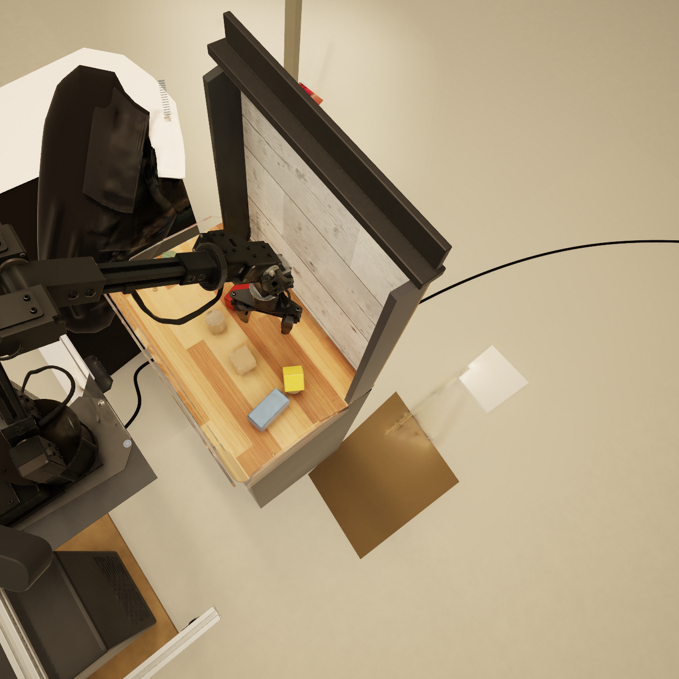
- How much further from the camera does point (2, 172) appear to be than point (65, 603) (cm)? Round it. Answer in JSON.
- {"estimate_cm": 24}
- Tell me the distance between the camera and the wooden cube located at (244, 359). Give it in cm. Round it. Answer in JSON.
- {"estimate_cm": 75}
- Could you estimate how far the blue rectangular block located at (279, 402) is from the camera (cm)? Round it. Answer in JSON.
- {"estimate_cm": 73}
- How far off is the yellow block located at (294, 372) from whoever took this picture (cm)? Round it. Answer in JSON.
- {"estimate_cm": 74}
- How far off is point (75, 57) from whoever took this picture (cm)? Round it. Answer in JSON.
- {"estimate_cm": 106}
